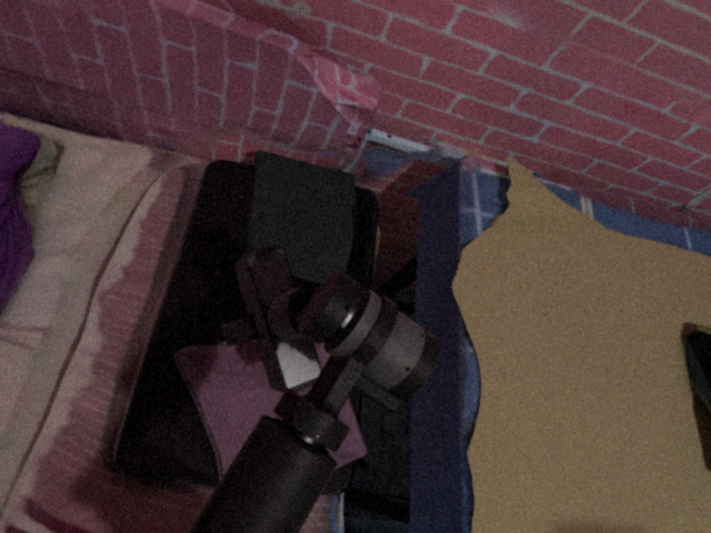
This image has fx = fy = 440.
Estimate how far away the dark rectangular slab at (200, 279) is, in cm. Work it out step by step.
Physical size ≈ 48.1 cm
Endpoints: (165, 481), (221, 160)
Apparent size = √((221 − 165)² + (481 − 160)²) = 326 px
Depth = focal length × physical size ÷ apparent size = 440 × 48.1 ÷ 326 = 64.9 cm
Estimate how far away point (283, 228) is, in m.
0.724
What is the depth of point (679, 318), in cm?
72.8
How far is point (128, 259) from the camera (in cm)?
67.8
